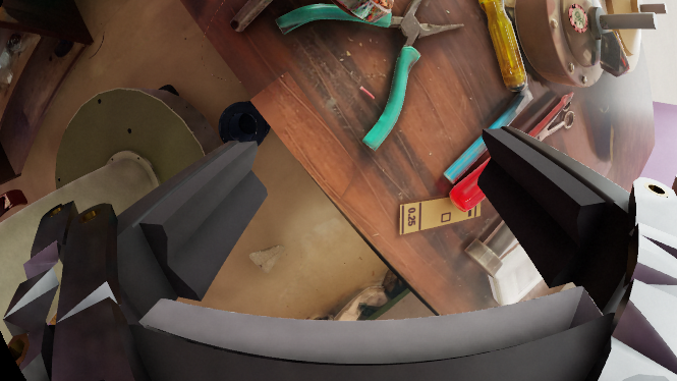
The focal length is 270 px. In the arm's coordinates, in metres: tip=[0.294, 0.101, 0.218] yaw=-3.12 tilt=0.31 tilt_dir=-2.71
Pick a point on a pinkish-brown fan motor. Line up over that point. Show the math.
Pinkish-brown fan motor: pixel (582, 37)
Going straight down, the gripper lands at: (329, 122)
Gap right in the image ≈ 0.242 m
Gap up in the image ≈ 0.085 m
Image right, in the arm's axes = (cos(yaw), sin(yaw)) = (cos(-3.12), sin(-3.12)) = (-1.000, -0.022)
Image up, in the arm's axes = (-sin(yaw), cos(yaw)) = (0.022, -1.000)
Move = gap right * image right + gap up * image up = 0.242 * (-1.000, -0.022) + 0.085 * (0.022, -1.000) = (-0.240, -0.090) m
Goal = tip + move = (0.294, 0.101) + (-0.240, -0.090) = (0.054, 0.011) m
Length of the move = sqrt((-0.240)^2 + (-0.090)^2) = 0.256 m
Lined up already (within 0.02 m)? 0.256 >= 0.02, so no
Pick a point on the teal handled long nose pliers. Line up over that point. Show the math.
Teal handled long nose pliers: pixel (298, 18)
Going straight down, the gripper lands at: (329, 122)
Gap right in the image ≈ -0.020 m
Gap up in the image ≈ 0.084 m
Image right, in the arm's axes = (cos(yaw), sin(yaw)) = (cos(-3.12), sin(-3.12)) = (-1.000, -0.022)
Image up, in the arm's axes = (-sin(yaw), cos(yaw)) = (0.022, -1.000)
Move = gap right * image right + gap up * image up = -0.020 * (-1.000, -0.022) + 0.084 * (0.022, -1.000) = (0.022, -0.084) m
Goal = tip + move = (0.294, 0.101) + (0.022, -0.084) = (0.316, 0.017) m
Length of the move = sqrt(0.022^2 + (-0.084)^2) = 0.087 m
Lined up already (within 0.02 m)? 0.087 >= 0.02, so no
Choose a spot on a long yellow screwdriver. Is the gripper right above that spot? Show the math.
Long yellow screwdriver: pixel (509, 47)
Going straight down, the gripper lands at: (329, 122)
Gap right in the image ≈ 0.174 m
Gap up in the image ≈ 0.067 m
Image right, in the arm's axes = (cos(yaw), sin(yaw)) = (cos(-3.12), sin(-3.12)) = (-1.000, -0.022)
Image up, in the arm's axes = (-sin(yaw), cos(yaw)) = (0.022, -1.000)
Move = gap right * image right + gap up * image up = 0.174 * (-1.000, -0.022) + 0.067 * (0.022, -1.000) = (-0.173, -0.071) m
Goal = tip + move = (0.294, 0.101) + (-0.173, -0.071) = (0.121, 0.030) m
Length of the move = sqrt((-0.173)^2 + (-0.071)^2) = 0.187 m
Lined up (within 0.02 m)? 0.187 >= 0.02, so no
